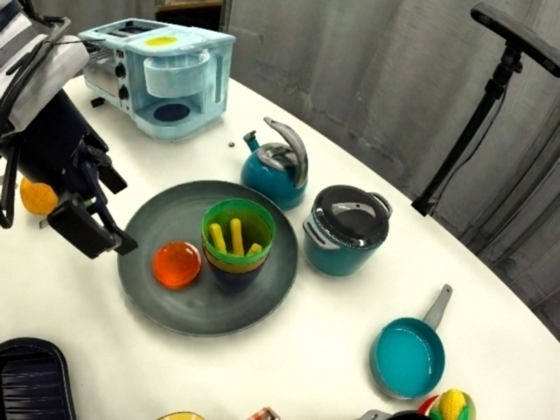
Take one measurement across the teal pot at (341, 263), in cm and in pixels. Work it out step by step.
Real span ≈ 9.8 cm
Edge pixels: (304, 233), (367, 260)
Span in pixels = √((367 - 304)² + (260 - 233)²) = 69 px
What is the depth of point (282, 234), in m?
0.41
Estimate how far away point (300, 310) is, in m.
0.36
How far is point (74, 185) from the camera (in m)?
0.18
